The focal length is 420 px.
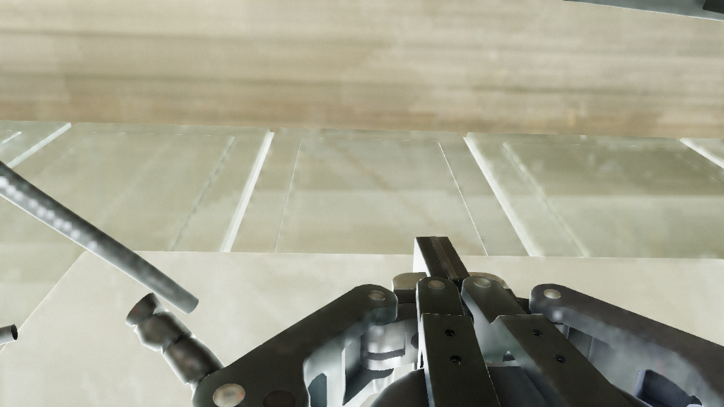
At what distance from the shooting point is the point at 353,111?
0.93 m

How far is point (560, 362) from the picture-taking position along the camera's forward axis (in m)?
0.08

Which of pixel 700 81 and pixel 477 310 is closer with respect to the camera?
pixel 477 310

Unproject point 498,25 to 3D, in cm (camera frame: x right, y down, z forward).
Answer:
(27.2, -35.4, 84.2)

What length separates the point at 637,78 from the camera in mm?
905

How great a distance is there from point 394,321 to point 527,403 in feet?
0.13

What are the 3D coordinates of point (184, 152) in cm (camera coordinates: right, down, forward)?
(-29.5, -8.5, 70.4)

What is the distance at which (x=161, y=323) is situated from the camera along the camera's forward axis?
105 millimetres

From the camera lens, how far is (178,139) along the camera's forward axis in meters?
0.74

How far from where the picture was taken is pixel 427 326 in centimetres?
9.4

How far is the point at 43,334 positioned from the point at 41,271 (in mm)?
351

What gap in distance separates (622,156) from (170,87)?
0.90m

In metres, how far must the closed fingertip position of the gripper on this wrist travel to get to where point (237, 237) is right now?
0.40

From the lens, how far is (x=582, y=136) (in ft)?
2.76

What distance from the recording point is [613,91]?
3.018 feet

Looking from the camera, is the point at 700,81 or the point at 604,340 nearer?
the point at 604,340

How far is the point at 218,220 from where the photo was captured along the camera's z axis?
55.1 cm

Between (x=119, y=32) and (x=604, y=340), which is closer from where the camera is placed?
(x=604, y=340)

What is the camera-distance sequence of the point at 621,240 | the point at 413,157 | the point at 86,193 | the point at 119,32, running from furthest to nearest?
the point at 119,32, the point at 413,157, the point at 86,193, the point at 621,240

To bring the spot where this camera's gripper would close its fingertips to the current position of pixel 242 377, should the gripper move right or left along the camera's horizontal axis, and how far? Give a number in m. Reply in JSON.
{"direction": "left", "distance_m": 0.049}

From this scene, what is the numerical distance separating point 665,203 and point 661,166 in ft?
0.47

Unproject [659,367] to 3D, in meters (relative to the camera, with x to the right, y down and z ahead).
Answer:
(0.068, 0.038, 0.097)

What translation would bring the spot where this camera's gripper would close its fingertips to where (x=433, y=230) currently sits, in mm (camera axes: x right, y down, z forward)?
(65, 12, 373)

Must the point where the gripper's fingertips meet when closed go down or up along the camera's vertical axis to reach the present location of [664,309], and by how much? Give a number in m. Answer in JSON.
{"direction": "down", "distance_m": 0.026}

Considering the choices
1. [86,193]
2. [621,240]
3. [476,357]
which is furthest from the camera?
[86,193]

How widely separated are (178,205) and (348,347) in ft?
1.70

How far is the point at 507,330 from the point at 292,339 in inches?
1.89
